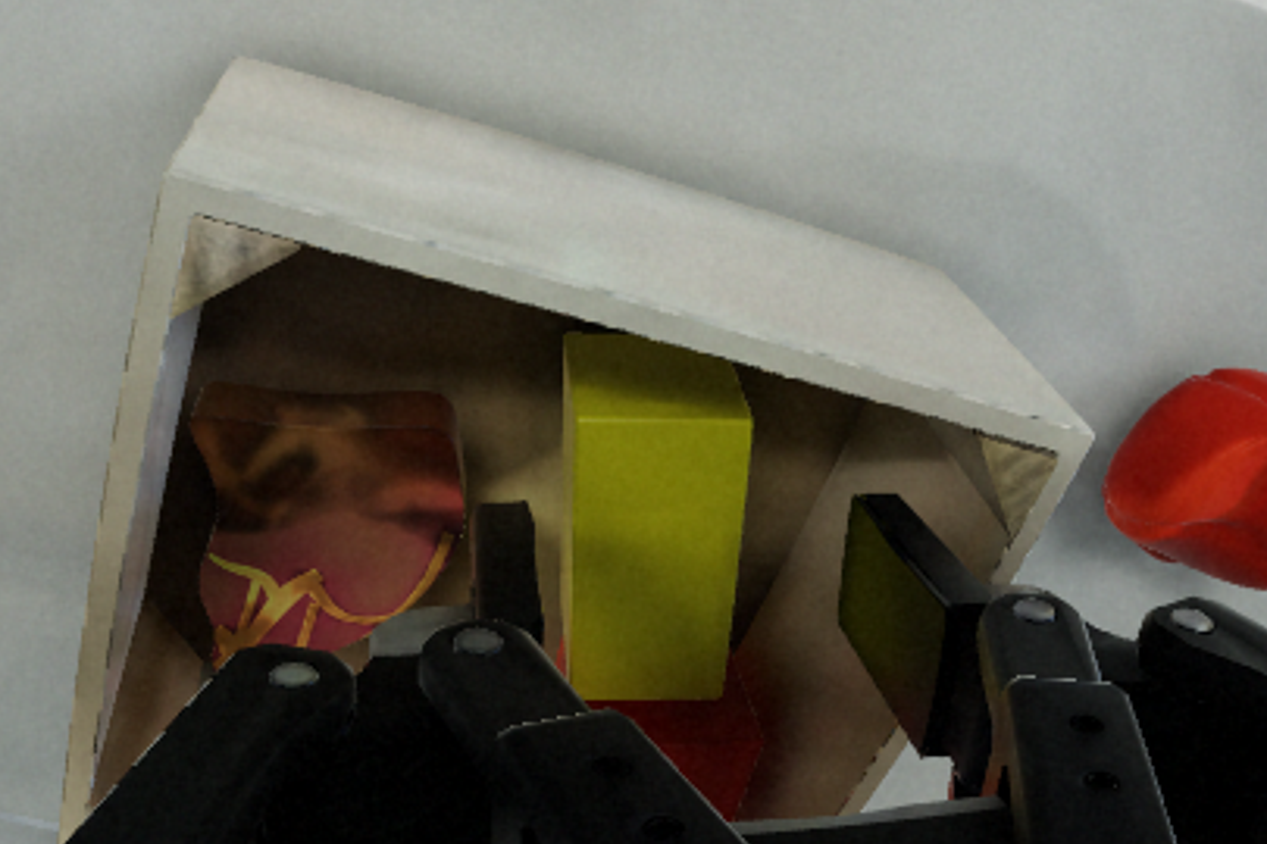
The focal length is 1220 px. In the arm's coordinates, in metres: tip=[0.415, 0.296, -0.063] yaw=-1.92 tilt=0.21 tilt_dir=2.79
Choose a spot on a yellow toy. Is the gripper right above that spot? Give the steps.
Yellow toy: at (671, 407)
Spot straight below the gripper: (658, 466)
Offset right in the image ≈ 0.001 m
Offset up in the image ≈ 0.009 m
Image right, in the arm's axes = (cos(yaw), sin(yaw)) = (cos(-1.92), sin(-1.92)) = (-0.342, -0.940)
Image up, in the arm's axes = (-sin(yaw), cos(yaw)) = (0.940, -0.342)
Move = offset right * image right + offset up * image up = 0.001 * (-0.342, -0.940) + 0.009 * (0.940, -0.342) = (0.008, -0.004) m
Goal = tip + move = (0.415, 0.296) + (0.008, -0.004) = (0.423, 0.292) m
Distance to move = sqrt(0.008^2 + (-0.004)^2) = 0.009 m
Lined up (within 0.02 m)? 0.009 < 0.02, so yes
